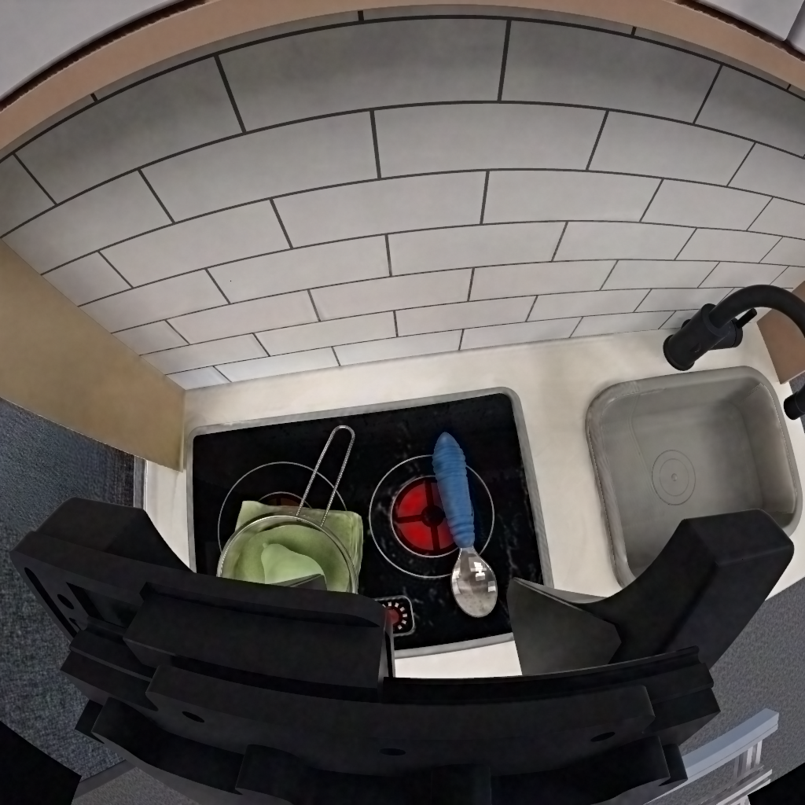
Input: The silver metal pot @ (225, 558): still ahead of the fingertips after they advance 30 mm in the direction they face? Yes or no?
Output: Yes.
Input: Pixel (186, 457): still ahead of the fingertips after they advance 200 mm in the direction they face? Yes or no?
Output: No.
Input: Pixel (281, 176): still ahead of the fingertips after they advance 160 mm in the direction they face? Yes or no?
Output: No.
Input: Pixel (214, 325): still ahead of the fingertips after they advance 70 mm in the direction they face? Yes or no?
Output: Yes.
Input: Relative to the gripper, is the silver metal pot @ (225, 558) on the left? Yes or no?
Output: Yes.
Input: Would the jaws have to travel up or down in the wrist-cam image to be aimed directly at pixel (281, 176)?
Output: Up, in its own frame.
Input: Left or right of the gripper: pixel (281, 176)?
Output: Pixel (281, 176)? left.
Input: Lateral offset, tool tip to pixel (214, 325)?
Output: 135 mm to the left to line up with pixel (214, 325).
